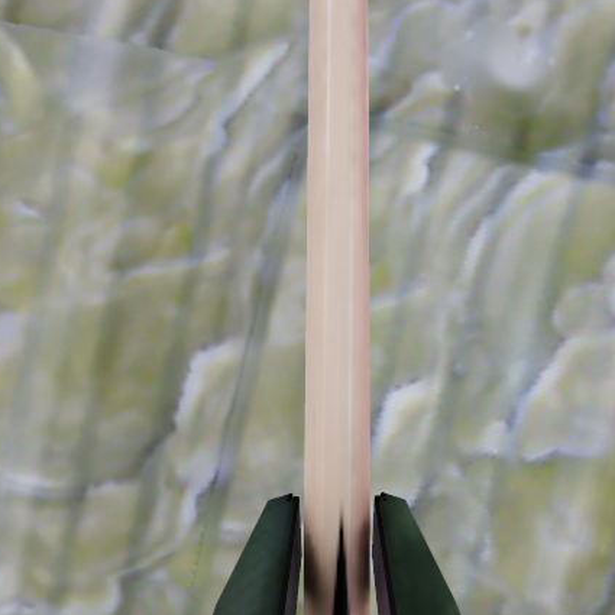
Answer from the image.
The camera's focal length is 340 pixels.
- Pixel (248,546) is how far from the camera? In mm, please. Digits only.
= 83
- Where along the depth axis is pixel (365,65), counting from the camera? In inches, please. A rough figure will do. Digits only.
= 2
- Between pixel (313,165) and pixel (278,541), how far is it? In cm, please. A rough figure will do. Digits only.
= 8
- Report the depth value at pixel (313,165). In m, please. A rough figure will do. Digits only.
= 0.07
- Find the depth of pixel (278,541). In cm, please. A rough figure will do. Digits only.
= 8
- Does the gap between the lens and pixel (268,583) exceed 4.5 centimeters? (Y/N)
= Y
